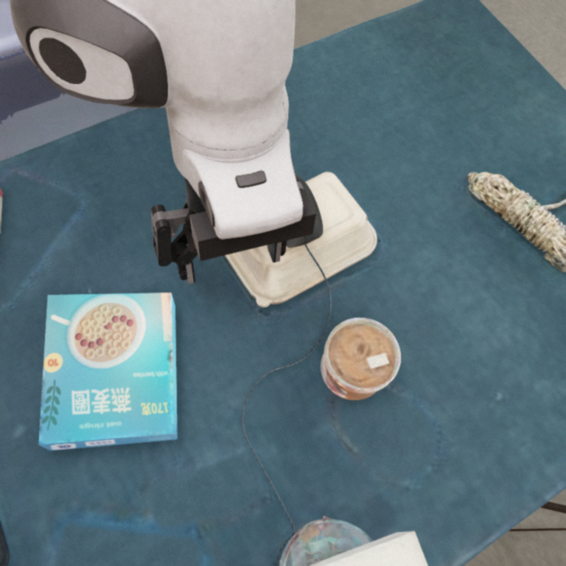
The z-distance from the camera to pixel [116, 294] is twenty-six inches.
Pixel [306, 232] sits eighteen inches from the camera.
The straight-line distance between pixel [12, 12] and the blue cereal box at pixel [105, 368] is fifteen inches.
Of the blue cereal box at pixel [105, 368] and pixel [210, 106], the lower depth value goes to pixel [210, 106].
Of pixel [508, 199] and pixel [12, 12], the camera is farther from pixel [508, 199].
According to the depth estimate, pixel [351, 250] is twenty-nine inches from the camera.
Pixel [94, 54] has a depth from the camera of fourteen inches.
